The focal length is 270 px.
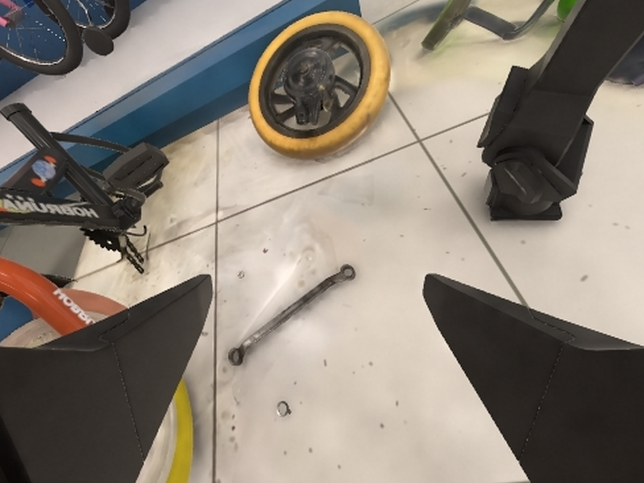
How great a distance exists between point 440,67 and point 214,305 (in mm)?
578

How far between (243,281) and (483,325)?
0.38 meters

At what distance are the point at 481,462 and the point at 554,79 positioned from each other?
0.32 meters

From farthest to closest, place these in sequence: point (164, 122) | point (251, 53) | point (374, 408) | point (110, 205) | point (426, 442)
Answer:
point (164, 122) → point (251, 53) → point (110, 205) → point (374, 408) → point (426, 442)

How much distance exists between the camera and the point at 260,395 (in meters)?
0.34

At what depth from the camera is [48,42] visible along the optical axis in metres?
1.03

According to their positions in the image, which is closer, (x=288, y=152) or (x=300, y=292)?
(x=300, y=292)

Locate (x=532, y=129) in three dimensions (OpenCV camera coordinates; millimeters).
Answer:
(165, -92, 228)

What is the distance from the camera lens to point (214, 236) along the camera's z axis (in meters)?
0.48

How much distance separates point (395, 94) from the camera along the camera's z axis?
499 millimetres

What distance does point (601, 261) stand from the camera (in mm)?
308

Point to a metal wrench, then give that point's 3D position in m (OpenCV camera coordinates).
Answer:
[251,339], at (-0.101, 0.130, 0.358)

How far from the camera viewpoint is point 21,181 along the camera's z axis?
11.60 inches

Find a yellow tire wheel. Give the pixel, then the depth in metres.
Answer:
(309, 91), 0.437 metres

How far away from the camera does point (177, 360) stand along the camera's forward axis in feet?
0.26

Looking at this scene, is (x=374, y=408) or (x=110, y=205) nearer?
(x=374, y=408)

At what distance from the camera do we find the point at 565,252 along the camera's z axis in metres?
0.32

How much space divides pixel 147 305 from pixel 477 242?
14.32 inches

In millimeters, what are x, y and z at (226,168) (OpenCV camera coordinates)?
(-220, -166, 559)
